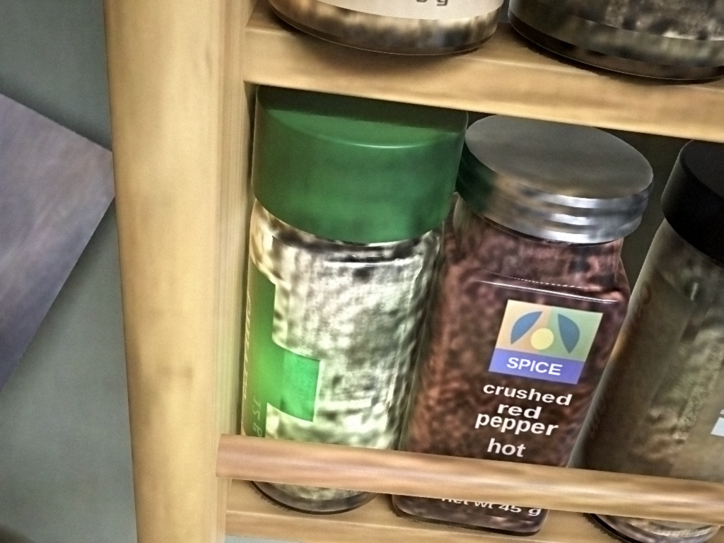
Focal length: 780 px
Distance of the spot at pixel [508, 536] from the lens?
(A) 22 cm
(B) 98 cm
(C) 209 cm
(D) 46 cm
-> (A) 22 cm
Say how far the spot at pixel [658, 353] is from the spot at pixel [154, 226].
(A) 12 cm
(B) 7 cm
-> (A) 12 cm
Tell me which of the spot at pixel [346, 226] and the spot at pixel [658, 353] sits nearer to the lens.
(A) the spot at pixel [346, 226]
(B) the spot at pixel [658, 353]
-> (A) the spot at pixel [346, 226]
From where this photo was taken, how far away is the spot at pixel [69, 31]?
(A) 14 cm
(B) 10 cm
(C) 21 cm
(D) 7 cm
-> (C) 21 cm
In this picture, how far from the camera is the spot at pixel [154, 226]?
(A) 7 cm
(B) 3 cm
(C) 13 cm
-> (C) 13 cm
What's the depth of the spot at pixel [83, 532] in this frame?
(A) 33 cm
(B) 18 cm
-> (A) 33 cm
